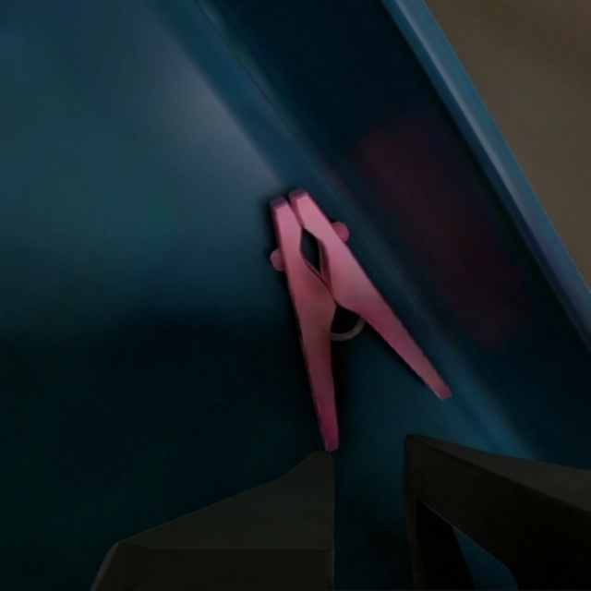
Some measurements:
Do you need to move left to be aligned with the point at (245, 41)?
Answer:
yes
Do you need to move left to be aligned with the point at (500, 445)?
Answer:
no
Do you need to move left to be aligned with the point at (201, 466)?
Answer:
yes
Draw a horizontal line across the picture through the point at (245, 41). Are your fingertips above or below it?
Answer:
In the picture, the fingertips are below the point at (245, 41).
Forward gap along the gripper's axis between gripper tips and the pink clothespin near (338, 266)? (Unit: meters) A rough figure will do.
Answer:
Still 0.02 meters.
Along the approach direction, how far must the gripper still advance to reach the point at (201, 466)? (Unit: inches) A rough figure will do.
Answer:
Close to 1 inch.
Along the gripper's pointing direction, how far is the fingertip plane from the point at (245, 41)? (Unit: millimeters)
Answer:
Roughly 23 millimeters.
